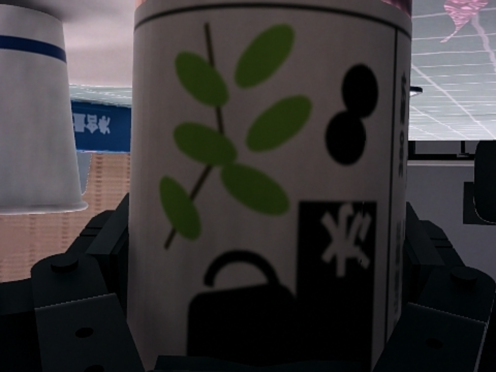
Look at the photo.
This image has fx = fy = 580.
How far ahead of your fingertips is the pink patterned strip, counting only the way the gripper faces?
Around 101mm
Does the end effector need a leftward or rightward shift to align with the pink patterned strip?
Right
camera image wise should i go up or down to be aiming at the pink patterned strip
Up
